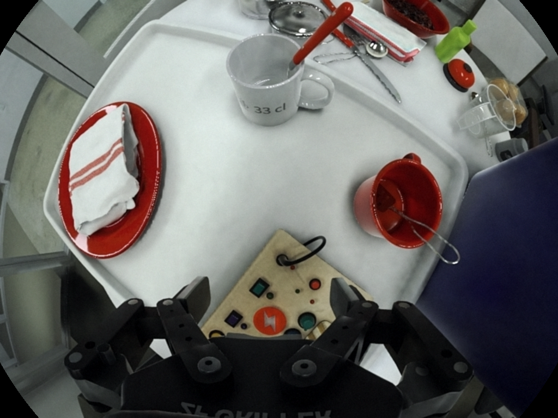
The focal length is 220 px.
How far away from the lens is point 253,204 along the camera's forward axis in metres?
0.275

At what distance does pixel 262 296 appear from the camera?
240mm

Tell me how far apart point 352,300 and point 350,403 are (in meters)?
0.064

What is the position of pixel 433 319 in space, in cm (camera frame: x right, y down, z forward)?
(19.3, 13.8, 20.2)

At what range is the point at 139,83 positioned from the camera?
0.288m

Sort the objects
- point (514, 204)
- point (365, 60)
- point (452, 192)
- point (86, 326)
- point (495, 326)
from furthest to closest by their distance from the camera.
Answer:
point (86, 326), point (365, 60), point (452, 192), point (514, 204), point (495, 326)

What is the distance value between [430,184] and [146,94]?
43.1 cm

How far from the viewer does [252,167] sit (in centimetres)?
27.7

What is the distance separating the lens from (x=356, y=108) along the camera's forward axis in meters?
0.278

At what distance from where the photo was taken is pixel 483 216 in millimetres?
199

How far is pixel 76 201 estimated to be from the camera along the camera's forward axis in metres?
0.232

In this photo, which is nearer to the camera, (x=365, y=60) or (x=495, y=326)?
(x=495, y=326)

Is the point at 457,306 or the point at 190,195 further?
the point at 190,195

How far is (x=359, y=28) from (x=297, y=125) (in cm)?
23.2

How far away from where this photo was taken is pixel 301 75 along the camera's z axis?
7.71 inches

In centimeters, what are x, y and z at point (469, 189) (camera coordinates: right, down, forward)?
(31.2, -3.2, 26.2)

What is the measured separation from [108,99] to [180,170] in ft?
0.781
